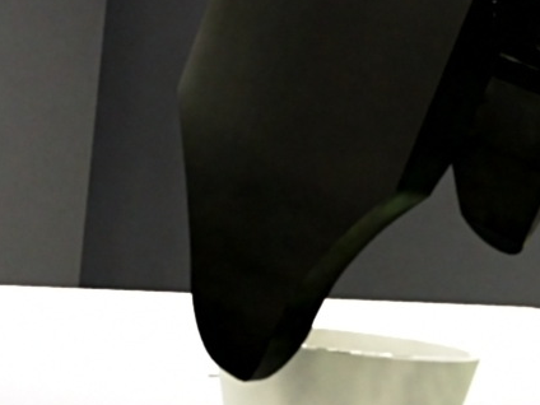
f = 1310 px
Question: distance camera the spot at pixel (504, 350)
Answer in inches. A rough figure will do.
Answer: Approximately 20 inches

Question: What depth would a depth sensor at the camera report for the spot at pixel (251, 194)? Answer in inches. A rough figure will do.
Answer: Approximately 6 inches

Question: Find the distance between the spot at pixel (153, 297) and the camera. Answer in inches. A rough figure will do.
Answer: Approximately 25 inches

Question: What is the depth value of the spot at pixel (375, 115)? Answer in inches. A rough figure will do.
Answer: Approximately 5 inches

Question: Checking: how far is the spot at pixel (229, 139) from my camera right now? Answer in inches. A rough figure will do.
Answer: Approximately 6 inches

